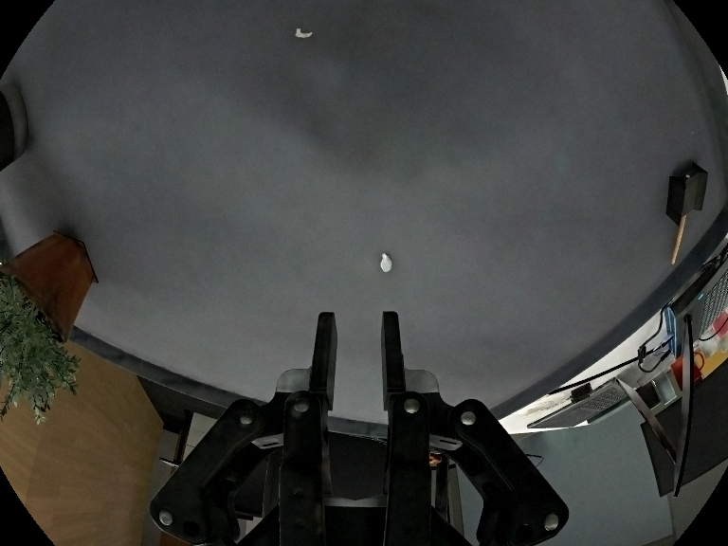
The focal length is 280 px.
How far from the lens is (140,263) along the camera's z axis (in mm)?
187

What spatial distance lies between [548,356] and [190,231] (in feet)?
1.323

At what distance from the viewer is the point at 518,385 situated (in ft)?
1.160

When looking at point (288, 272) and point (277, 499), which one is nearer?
point (288, 272)

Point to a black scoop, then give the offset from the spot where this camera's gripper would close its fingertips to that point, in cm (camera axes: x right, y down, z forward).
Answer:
(676, 207), offset (27.2, -8.0, 0.7)

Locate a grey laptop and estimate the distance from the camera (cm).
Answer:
[596,405], 52.6 cm

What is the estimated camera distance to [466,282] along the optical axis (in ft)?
0.672

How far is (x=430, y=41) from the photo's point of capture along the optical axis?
98mm

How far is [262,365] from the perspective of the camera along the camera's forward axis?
290mm

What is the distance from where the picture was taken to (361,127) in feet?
0.426

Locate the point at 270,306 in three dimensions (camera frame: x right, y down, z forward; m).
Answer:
(-0.076, 0.027, 0.221)

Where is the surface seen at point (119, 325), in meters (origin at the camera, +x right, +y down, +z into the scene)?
(-0.297, 0.064, 0.252)

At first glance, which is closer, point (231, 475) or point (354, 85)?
point (231, 475)

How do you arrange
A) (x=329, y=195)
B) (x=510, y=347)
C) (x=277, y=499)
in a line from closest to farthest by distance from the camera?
(x=329, y=195)
(x=510, y=347)
(x=277, y=499)

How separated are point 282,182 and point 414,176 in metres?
0.074

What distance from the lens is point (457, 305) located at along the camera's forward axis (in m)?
0.223

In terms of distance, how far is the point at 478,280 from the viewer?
0.204 meters

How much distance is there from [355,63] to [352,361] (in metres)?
0.256

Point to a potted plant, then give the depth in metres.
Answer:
(60, 291), 0.139 metres

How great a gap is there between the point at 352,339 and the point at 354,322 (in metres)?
0.026
